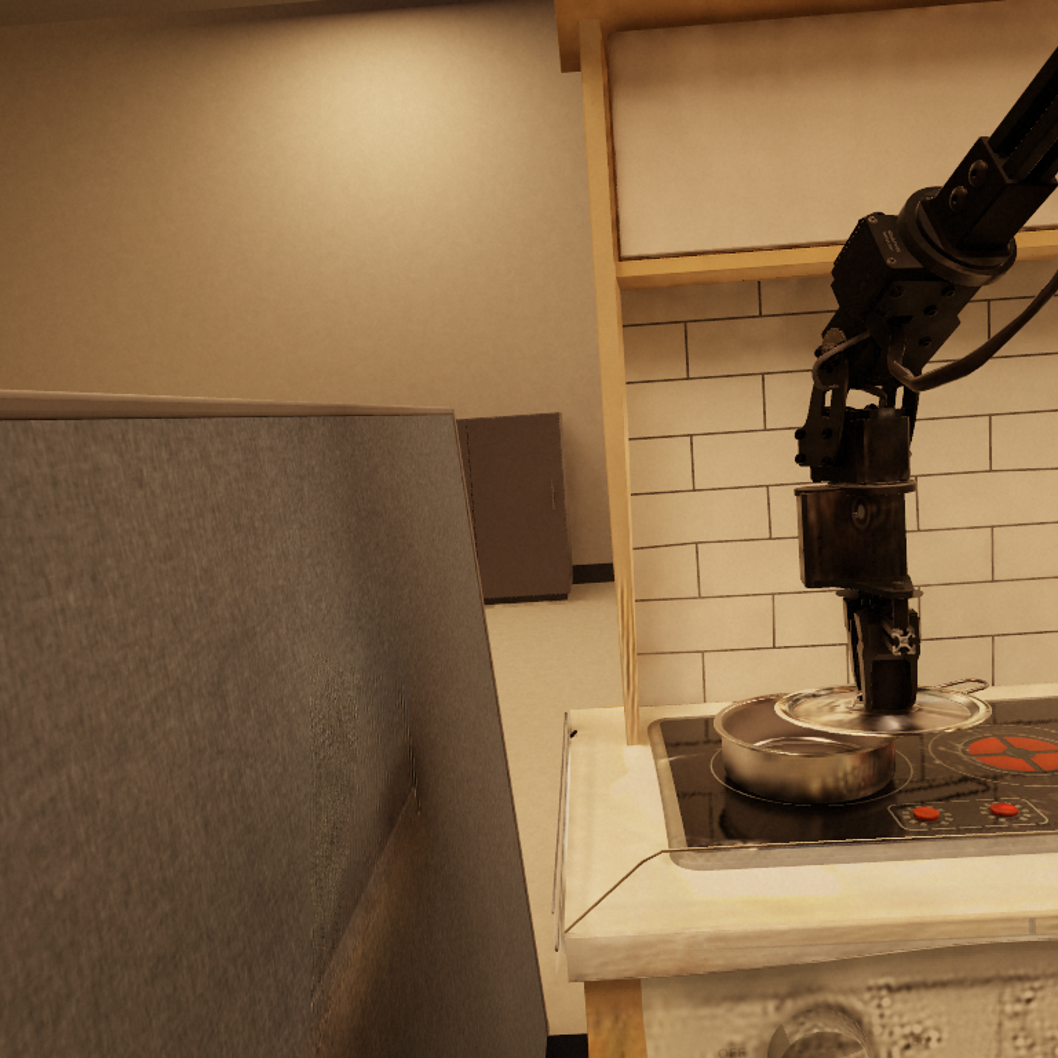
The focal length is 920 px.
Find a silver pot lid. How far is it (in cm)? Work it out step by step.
Pixel: (931, 707)
Endpoints: (774, 708), (991, 712)
Size in pixels = √((991 − 774)² + (712 − 708)²) = 217 px
True size ≈ 9.9 cm
Depth = focal length × true size / size in pixels = 920 × 9.9 / 217 = 42.0 cm
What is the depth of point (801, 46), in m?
0.525
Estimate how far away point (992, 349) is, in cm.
31.6
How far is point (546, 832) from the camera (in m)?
1.971
